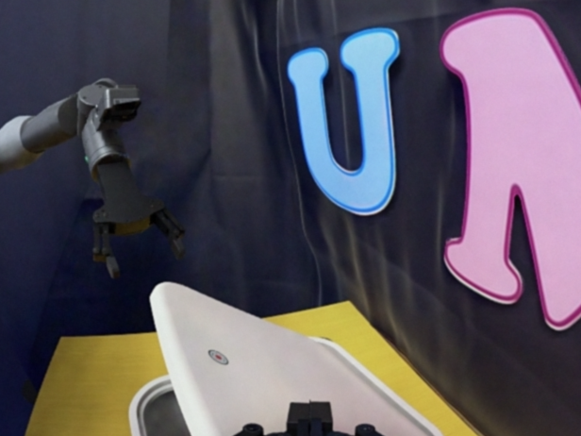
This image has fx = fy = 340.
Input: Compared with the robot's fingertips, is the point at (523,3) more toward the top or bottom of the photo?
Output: top
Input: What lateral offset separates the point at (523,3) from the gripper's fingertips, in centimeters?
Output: 18 to the right
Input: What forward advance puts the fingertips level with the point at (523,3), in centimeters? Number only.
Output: 7
